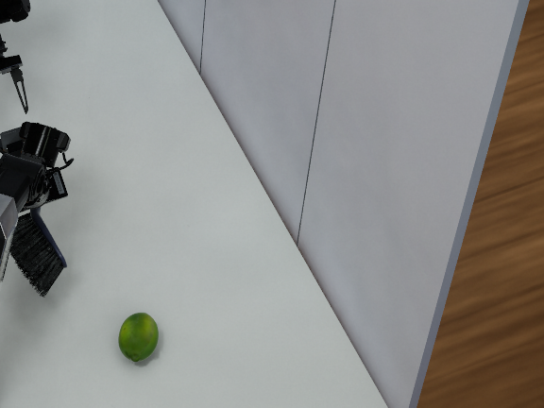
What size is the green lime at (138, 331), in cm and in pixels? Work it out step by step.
Actual span ≈ 8.0 cm
Opposite edges: (138, 312), (138, 361)
Span in pixels = 361 − 312 = 49 px
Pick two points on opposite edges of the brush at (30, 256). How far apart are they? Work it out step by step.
Actual span ≈ 7.1 cm
Opposite edges: (16, 263), (56, 244)
Span in pixels = √((56 − 16)² + (263 − 244)²) = 44 px
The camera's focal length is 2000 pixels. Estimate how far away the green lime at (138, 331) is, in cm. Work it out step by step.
Distance = focal length × actual span ÷ span in pixels = 2000 × 8.0 ÷ 49 = 326.5 cm
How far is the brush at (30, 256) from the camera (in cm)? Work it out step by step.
Distance = focal length × actual span ÷ span in pixels = 2000 × 7.1 ÷ 44 = 322.7 cm
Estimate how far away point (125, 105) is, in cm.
354.5
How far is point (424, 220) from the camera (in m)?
2.841
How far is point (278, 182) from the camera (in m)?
3.402
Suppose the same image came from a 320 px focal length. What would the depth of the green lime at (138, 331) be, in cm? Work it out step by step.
Distance = focal length × actual span ÷ span in pixels = 320 × 8.0 ÷ 49 = 52.2 cm
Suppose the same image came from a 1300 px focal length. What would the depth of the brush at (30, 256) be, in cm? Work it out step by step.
Distance = focal length × actual span ÷ span in pixels = 1300 × 7.1 ÷ 44 = 209.8 cm
